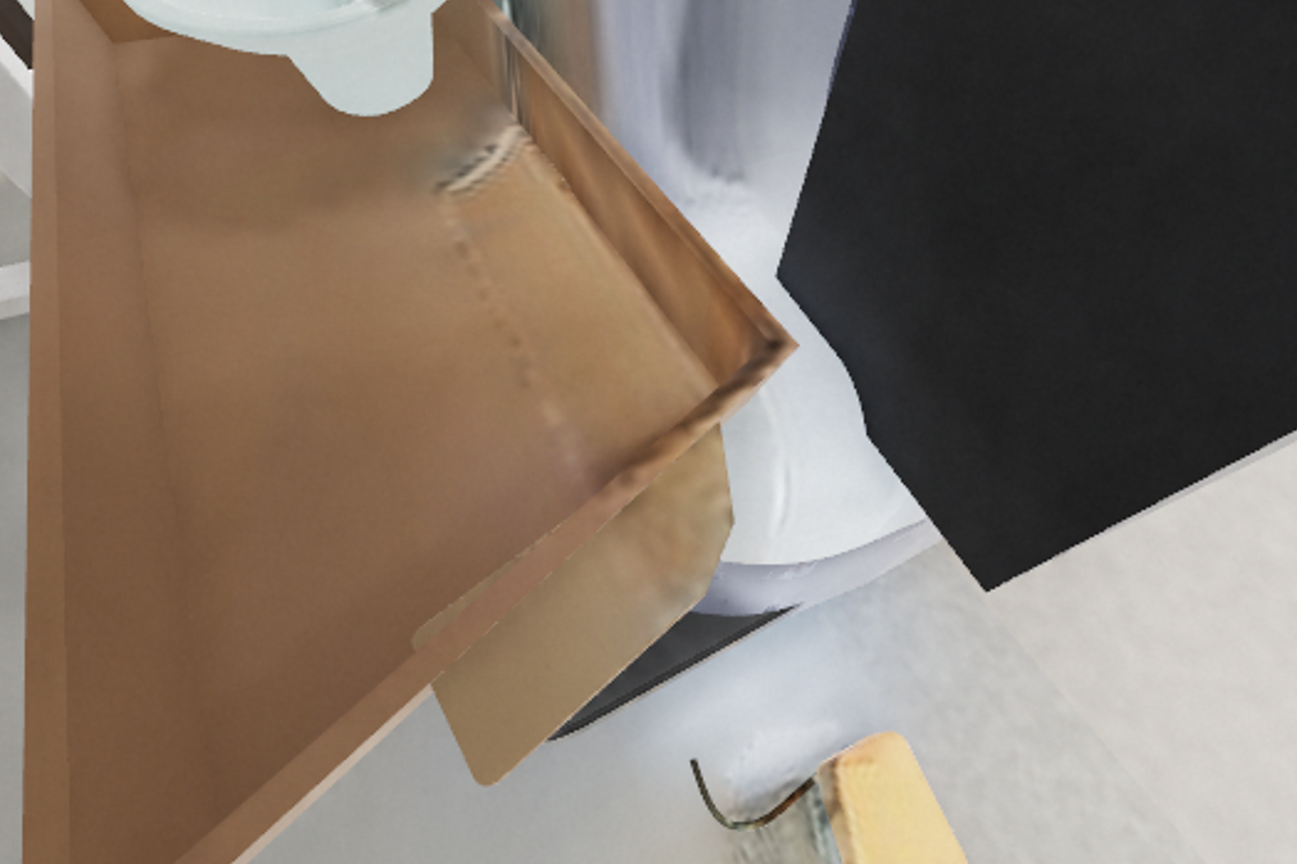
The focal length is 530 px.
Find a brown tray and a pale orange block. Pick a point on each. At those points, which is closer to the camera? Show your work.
Brown tray: at (523, 493), depth ≈ 15.8 cm
Pale orange block: at (909, 825), depth ≈ 41.6 cm
Compare the depths: 15.8 < 41.6
Closer to the camera: brown tray
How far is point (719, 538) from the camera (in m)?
0.125
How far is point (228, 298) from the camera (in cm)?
19.4
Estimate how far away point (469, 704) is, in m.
0.106
